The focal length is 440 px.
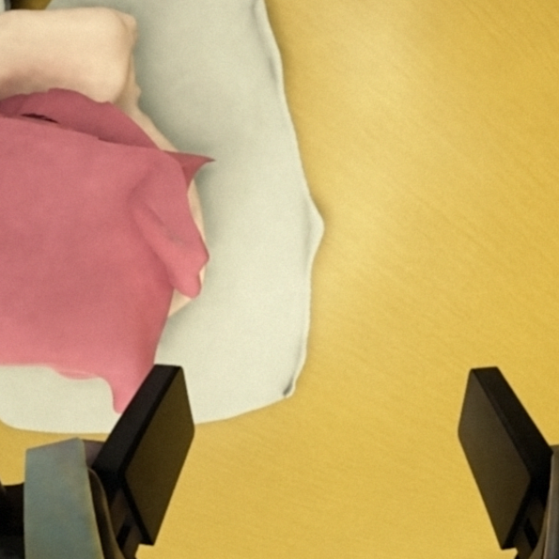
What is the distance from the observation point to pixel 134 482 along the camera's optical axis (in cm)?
7.0

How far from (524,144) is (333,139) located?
0.425 feet

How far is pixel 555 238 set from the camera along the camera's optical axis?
10.53 inches

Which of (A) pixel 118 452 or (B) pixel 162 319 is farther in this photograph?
(B) pixel 162 319

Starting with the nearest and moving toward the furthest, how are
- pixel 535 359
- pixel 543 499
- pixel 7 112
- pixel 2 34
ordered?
pixel 543 499
pixel 2 34
pixel 7 112
pixel 535 359

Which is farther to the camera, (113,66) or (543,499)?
(113,66)

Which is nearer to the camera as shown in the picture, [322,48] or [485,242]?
[322,48]

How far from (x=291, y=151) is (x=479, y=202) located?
4.86 inches

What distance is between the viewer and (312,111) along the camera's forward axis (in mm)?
224

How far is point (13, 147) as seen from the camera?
0.135m

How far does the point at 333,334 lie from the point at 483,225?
119 millimetres

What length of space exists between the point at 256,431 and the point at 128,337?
0.133m

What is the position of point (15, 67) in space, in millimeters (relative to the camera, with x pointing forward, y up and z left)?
(149, 86, 116)

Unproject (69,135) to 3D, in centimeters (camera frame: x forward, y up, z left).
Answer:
(14.6, 5.1, 8.0)

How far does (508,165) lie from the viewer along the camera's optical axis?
0.806 ft

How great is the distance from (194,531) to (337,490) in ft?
0.407

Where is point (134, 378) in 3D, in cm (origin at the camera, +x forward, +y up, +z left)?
(20.9, -5.0, 7.3)

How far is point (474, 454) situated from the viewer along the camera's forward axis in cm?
8.7

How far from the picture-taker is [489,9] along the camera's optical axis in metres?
0.209

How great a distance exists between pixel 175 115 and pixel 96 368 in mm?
133

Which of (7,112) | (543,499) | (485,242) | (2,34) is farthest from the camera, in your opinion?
(485,242)

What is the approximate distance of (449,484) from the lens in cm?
33.9

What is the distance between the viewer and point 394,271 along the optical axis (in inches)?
10.29
